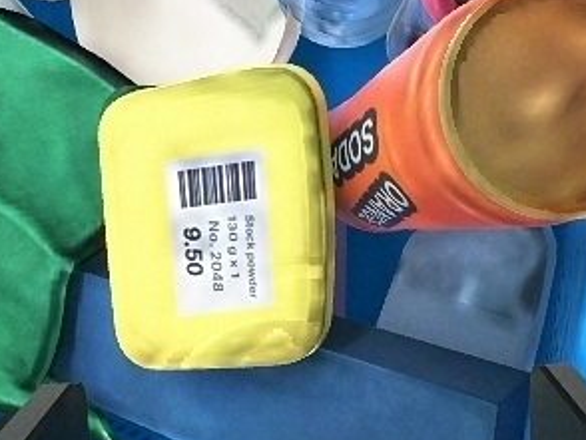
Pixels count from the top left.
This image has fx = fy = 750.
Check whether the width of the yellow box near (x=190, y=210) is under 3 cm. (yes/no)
No.
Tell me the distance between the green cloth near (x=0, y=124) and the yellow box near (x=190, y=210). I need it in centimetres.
13.4 cm.
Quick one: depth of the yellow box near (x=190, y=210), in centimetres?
23.6 cm.
